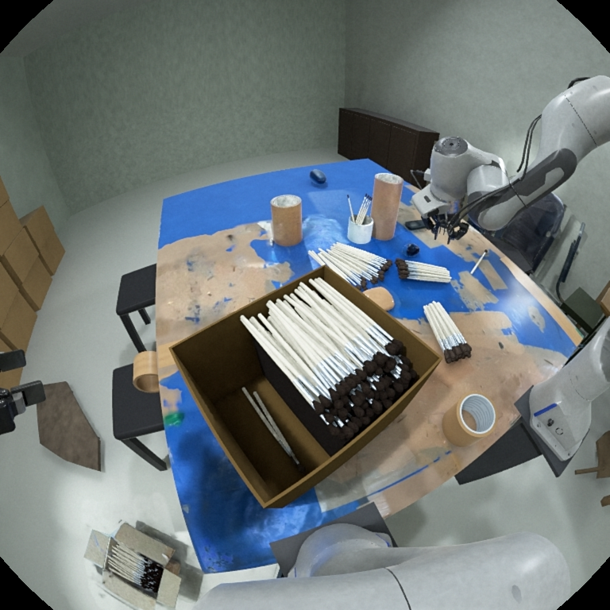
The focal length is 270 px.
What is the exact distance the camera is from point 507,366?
0.553 metres

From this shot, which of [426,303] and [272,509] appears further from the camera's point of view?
[426,303]

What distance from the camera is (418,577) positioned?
0.087 meters

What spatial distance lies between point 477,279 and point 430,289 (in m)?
0.203

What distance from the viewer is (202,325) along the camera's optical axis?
0.669 m

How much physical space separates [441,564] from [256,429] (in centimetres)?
43.7

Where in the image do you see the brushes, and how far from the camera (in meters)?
[320,376], 0.357 meters

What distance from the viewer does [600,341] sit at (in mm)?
305

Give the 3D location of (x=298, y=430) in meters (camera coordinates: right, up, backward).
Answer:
(-0.013, -0.241, -0.483)

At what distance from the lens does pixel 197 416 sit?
503 mm

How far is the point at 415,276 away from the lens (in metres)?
0.747

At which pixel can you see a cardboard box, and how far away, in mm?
(133, 534), 673 mm

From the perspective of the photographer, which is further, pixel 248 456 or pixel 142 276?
pixel 142 276

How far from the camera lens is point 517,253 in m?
1.391

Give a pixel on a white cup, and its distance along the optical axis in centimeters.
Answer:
(360, 236), 87.3 centimeters

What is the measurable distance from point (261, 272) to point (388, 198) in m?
0.461

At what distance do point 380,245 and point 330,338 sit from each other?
574mm

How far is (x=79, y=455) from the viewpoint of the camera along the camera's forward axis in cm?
94.6

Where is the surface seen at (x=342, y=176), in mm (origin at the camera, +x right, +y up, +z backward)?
(201, 683, -1332)

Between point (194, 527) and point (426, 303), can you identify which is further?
point (426, 303)
